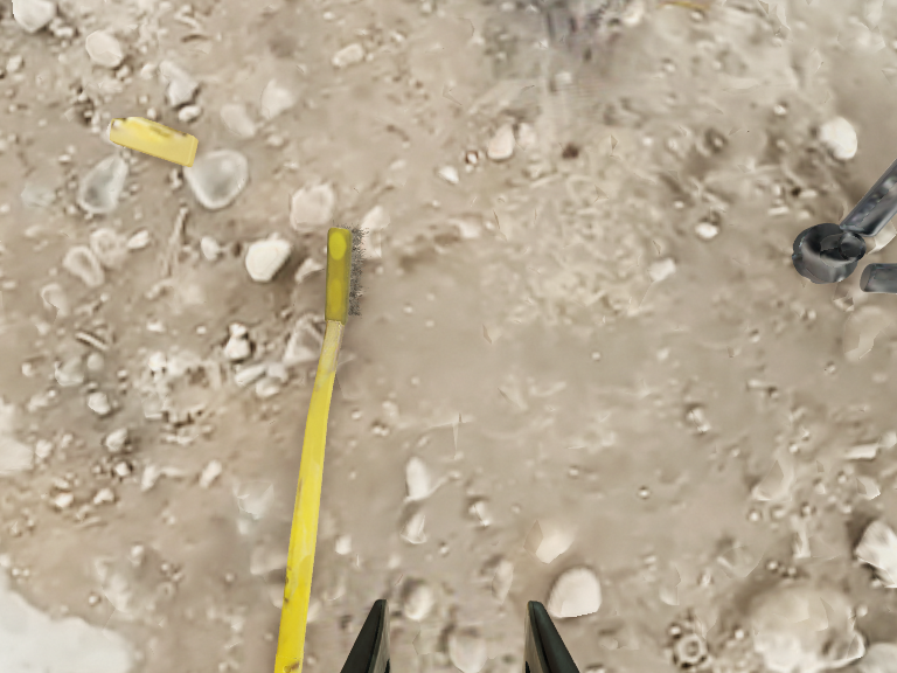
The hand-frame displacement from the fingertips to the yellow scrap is 168 mm to the left, 144 mm up and 152 mm forward.
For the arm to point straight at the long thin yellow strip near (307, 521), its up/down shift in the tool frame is 35 mm down.
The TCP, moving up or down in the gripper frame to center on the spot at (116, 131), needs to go 146 mm up.
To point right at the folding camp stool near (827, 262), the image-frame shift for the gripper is up.
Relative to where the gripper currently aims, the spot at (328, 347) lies 60 mm to the left and 44 mm up.
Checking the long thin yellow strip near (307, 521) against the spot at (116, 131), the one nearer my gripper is the long thin yellow strip.
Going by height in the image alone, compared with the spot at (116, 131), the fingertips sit lower.
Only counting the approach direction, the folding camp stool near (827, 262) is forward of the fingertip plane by 129 mm.
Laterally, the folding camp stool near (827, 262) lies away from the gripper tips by 205 mm to the right.
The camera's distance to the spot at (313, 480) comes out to 169 mm.
